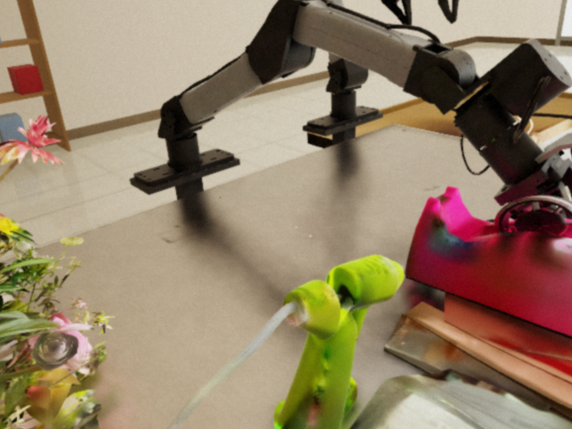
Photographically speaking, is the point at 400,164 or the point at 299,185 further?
the point at 400,164

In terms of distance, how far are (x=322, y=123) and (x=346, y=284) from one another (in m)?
0.85

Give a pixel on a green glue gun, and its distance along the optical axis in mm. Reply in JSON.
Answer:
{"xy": [308, 419], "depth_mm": 380}

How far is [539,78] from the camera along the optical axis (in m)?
0.55

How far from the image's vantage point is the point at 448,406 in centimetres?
41.0

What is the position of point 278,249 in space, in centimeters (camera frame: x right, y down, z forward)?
(-1.1, 5.0, 69.9)

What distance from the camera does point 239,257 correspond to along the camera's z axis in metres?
0.69

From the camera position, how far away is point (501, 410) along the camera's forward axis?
0.42 m

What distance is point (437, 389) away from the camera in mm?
429

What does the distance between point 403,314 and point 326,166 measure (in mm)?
490

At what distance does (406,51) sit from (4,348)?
0.57m

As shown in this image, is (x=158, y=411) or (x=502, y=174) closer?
(x=158, y=411)

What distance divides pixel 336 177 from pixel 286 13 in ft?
1.13

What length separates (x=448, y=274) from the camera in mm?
557

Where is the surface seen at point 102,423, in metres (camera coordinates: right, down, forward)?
(-0.163, 0.186, 0.437)

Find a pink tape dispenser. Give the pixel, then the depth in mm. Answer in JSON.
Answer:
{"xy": [553, 269], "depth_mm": 477}

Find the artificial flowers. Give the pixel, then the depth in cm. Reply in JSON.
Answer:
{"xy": [41, 383], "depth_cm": 41.7}

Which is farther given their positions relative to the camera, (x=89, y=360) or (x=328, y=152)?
(x=328, y=152)

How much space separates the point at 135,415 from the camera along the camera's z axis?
443 millimetres

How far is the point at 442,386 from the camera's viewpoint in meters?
0.44
